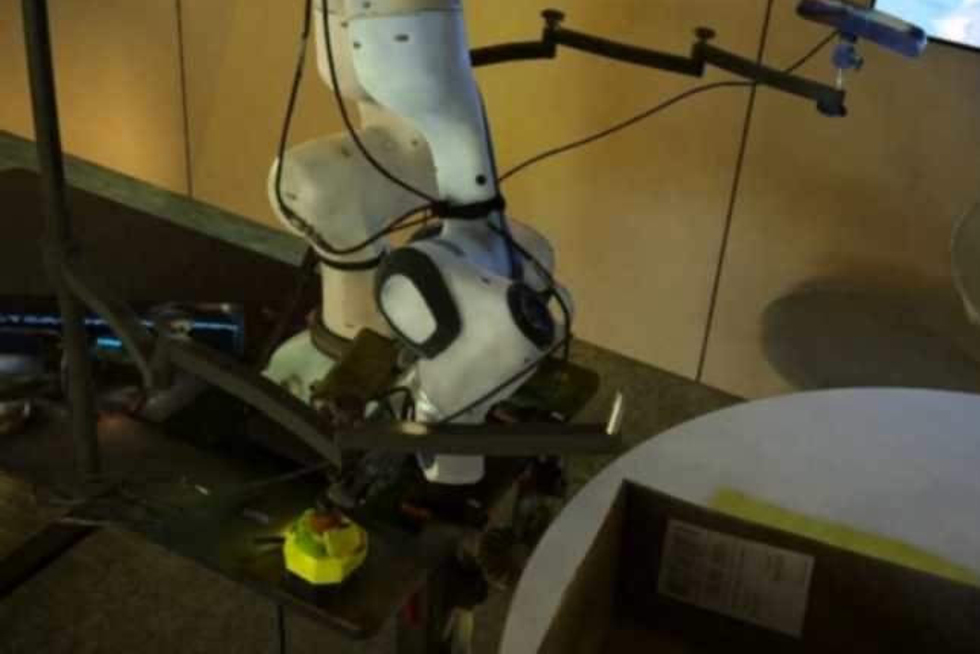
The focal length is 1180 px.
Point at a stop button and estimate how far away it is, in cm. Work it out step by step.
Location: (320, 555)
Opposite edges: (293, 591), (346, 518)
Size in pixels = √((346 − 293)² + (591 − 518)²) = 90 px
Actual size ≈ 9.6 cm
Distance = focal length × actual size ÷ size in pixels = 1180 × 9.6 ÷ 90 = 125.9 cm
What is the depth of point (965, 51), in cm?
252.1
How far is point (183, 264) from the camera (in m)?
1.89
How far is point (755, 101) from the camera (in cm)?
278.5
